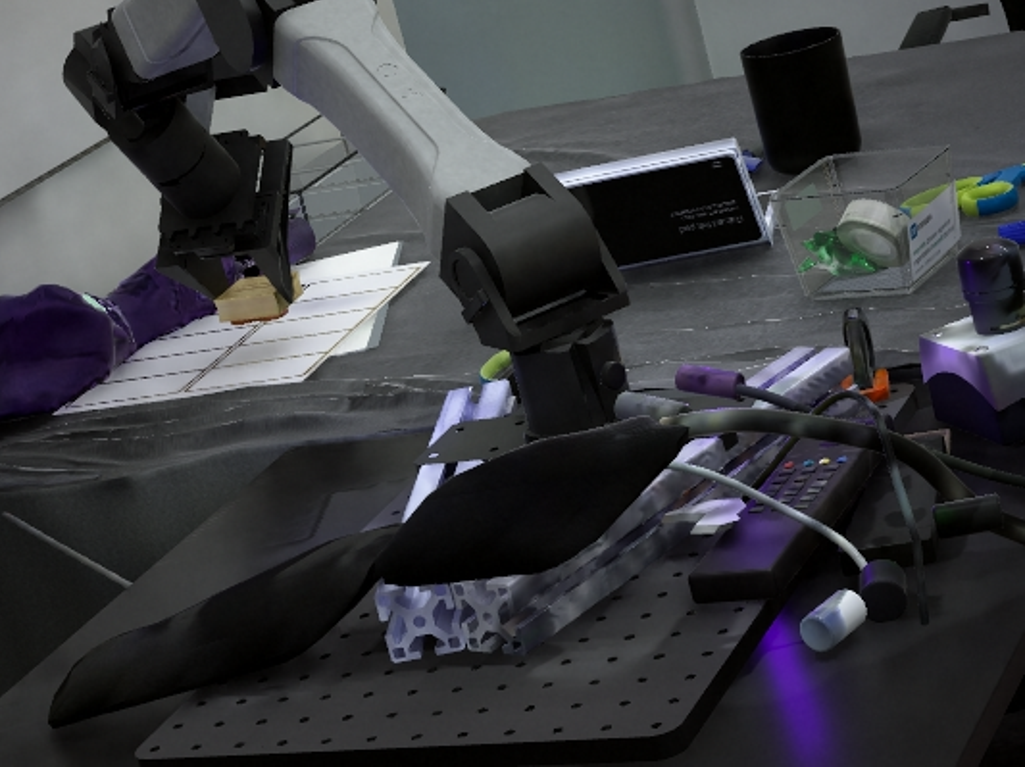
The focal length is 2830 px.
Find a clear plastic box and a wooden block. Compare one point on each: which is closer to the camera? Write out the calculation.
Clear plastic box: at (839, 239), depth ≈ 191.8 cm
Wooden block: at (239, 310), depth ≈ 216.2 cm
Depths: 191.8 < 216.2
Closer: clear plastic box
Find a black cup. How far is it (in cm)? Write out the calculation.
Position in the image: (804, 114)
Edge pixels: (754, 113), (851, 89)
Span in pixels = √((851 - 754)² + (113 - 89)²) = 100 px
Physical span ≈ 8.0 cm
Distance from the camera = focal length · physical span / span in pixels = 2830 · 8.0 / 100 = 226.4 cm
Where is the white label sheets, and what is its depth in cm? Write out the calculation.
Position in the image: (202, 356)
Edge pixels: (81, 411), (389, 299)
Span in pixels = √((389 - 81)² + (411 - 299)²) = 328 px
Physical span ≈ 26.3 cm
Distance from the camera = focal length · physical span / span in pixels = 2830 · 26.3 / 328 = 226.9 cm
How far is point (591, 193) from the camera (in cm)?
206.7
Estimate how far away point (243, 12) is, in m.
1.733
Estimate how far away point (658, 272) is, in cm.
213.3
